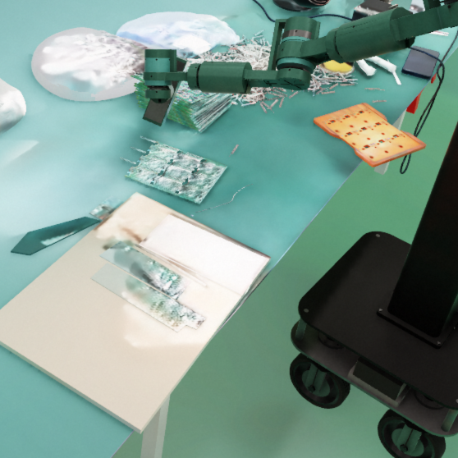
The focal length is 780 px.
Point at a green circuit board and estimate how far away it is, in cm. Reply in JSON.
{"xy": [160, 157], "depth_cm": 176.9}
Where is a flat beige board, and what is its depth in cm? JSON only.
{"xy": [40, 329], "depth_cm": 134.6}
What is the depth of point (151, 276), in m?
1.465
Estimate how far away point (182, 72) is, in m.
1.497
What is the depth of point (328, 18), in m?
2.431
